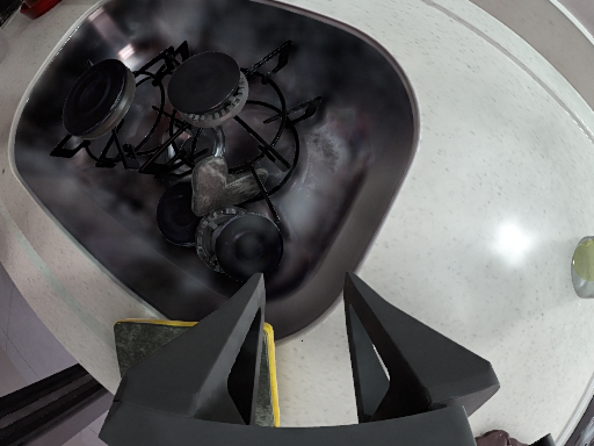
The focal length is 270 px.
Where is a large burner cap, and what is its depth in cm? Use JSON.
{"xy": [89, 90], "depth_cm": 21.8}
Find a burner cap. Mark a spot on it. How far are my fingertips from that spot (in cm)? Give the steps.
Where the fingertips would meet: at (304, 282), depth: about 11.7 cm
Burner cap: at (261, 252), depth: about 29.1 cm
Ahead = object depth - fingertip depth = 29.1 - 11.7 = 17.4 cm
Right of the fingertips: about -4.2 cm
Down from the fingertips: about 0.6 cm
Total distance = sqrt(ahead^2 + right^2 + down^2) = sqrt(17.4^2 + (-4.2)^2 + 0.6^2) = 17.9 cm
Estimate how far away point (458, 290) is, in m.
0.170
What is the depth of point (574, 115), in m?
0.181
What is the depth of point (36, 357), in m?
0.927
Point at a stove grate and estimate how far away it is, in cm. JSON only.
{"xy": [63, 152], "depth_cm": 25.2}
